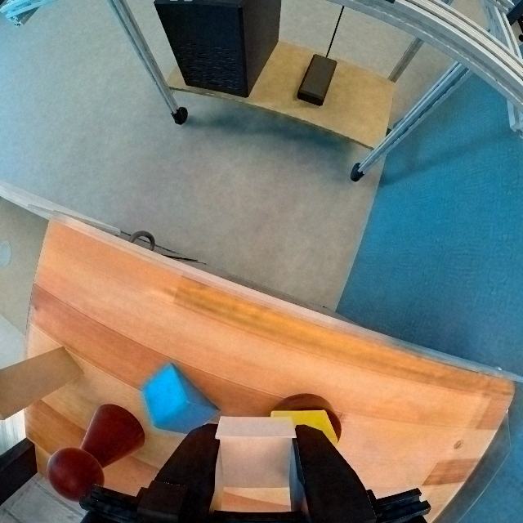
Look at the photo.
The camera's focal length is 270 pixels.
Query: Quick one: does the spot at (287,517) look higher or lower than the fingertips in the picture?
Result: Lower
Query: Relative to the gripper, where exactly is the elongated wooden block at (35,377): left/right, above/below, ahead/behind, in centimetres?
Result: Left 12.1 centimeters, then up 1.1 centimeters, then forward 1.0 centimeters
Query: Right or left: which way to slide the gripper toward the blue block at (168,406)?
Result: Left
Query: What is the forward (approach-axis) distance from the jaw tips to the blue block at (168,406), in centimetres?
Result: 3.3 centimeters
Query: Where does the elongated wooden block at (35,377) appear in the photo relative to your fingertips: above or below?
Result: Above
